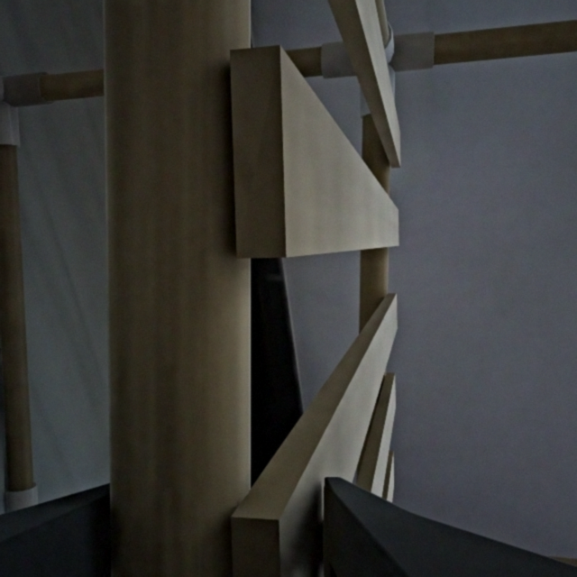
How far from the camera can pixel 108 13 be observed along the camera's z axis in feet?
0.234

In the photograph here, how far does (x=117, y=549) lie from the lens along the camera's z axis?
7.5 centimetres

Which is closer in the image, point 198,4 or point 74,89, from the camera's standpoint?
point 198,4

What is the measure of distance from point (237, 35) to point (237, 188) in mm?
18

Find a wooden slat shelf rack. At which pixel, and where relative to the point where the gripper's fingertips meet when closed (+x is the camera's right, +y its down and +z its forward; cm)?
(180,187), offset (-0.4, -4.7, -3.1)

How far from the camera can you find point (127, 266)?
0.071 meters

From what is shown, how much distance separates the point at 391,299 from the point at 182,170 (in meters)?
0.294

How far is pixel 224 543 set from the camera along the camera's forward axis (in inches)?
2.92

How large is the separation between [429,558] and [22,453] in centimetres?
45.9

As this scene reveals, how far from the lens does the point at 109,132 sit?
7.2 cm

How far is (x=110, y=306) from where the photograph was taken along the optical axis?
74 mm

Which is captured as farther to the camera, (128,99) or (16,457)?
(16,457)

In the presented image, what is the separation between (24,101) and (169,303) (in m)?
0.413

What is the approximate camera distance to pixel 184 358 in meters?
0.070

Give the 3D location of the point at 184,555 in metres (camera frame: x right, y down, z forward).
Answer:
(-0.012, 0.030, 0.072)

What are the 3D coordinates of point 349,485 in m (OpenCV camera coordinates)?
(0.008, 0.027, 0.087)

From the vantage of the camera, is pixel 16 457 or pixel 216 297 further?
pixel 16 457

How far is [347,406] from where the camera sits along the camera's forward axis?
0.135 meters
